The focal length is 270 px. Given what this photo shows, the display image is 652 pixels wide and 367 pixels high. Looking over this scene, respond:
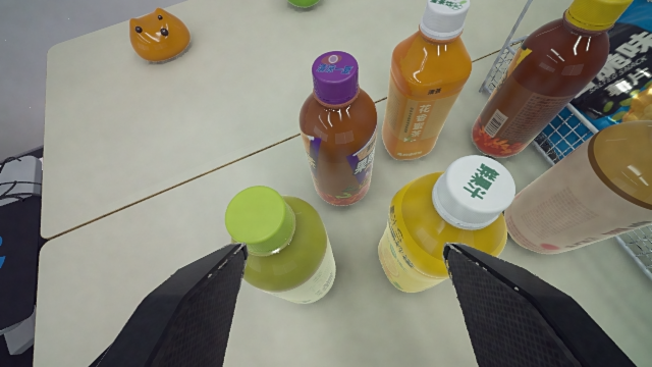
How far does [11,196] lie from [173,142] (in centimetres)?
49.7

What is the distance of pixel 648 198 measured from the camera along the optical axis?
0.148m

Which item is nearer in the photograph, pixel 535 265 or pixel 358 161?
pixel 358 161

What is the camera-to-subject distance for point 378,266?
0.872 feet

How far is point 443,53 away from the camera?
199mm

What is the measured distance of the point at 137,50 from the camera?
421mm

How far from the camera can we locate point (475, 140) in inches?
12.00

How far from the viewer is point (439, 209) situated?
0.425ft

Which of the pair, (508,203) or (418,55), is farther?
(418,55)

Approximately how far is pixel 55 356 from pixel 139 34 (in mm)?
416

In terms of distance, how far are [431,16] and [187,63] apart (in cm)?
39.3

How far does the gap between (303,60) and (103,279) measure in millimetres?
373

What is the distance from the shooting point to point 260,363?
0.778 feet

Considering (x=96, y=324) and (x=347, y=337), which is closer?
(x=347, y=337)

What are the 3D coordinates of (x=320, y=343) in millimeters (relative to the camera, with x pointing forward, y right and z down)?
(240, -5, 142)

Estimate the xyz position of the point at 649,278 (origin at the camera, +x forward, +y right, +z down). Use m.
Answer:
(0.241, 0.289, 0.085)

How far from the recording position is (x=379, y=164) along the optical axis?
31.8 centimetres
